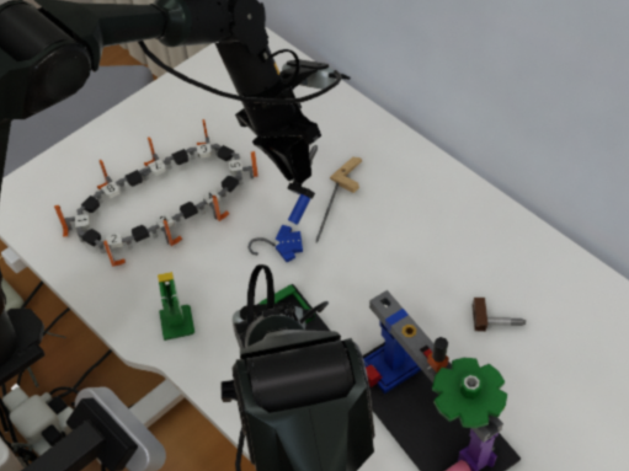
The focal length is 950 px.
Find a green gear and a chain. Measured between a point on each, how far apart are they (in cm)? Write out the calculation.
Green gear: at (488, 394), depth ≈ 110.1 cm
Chain: at (164, 219), depth ≈ 141.1 cm
Difference across the image ≈ 48.7 cm
Depth difference = 141.1 - 110.1 = 31.0 cm
Straight-line distance = sqrt(difference across the image^2 + depth difference^2) = sqrt(48.7^2 + 31.0^2) = 57.7 cm
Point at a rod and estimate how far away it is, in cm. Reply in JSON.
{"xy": [352, 164], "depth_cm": 149.9}
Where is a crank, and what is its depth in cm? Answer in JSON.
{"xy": [298, 215], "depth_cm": 119.4}
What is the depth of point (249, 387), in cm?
68.8
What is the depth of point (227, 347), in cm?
131.4
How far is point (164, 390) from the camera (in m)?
2.042
